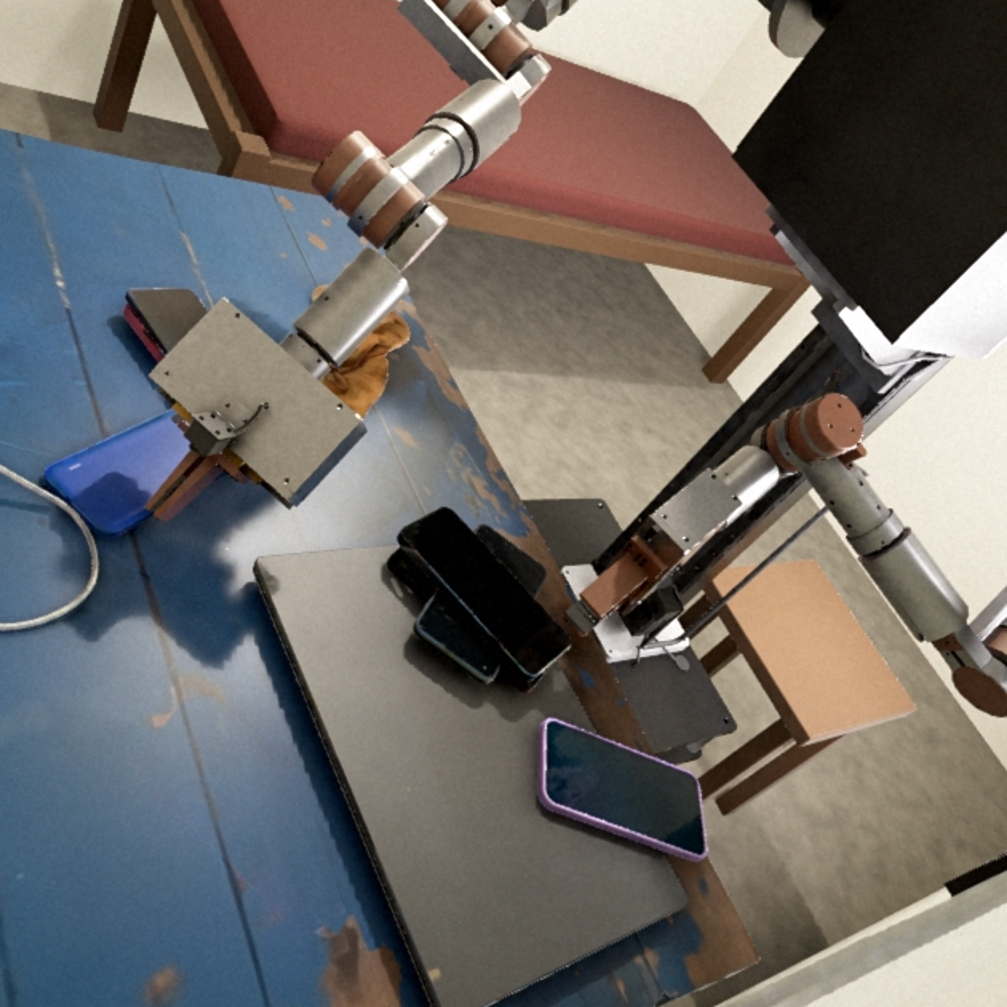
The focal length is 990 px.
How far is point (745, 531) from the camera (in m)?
1.351
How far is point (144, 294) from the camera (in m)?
0.914
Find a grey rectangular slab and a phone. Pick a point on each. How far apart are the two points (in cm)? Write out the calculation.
Grey rectangular slab: at (433, 752), depth: about 75.0 cm
Phone: at (603, 790), depth: about 79.9 cm
Difference across the image: about 14.1 cm
Depth difference = 79.9 - 75.0 = 4.9 cm
Total distance = sqrt(difference across the image^2 + depth difference^2) = sqrt(14.1^2 + 4.9^2) = 14.9 cm
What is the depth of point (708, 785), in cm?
169.5
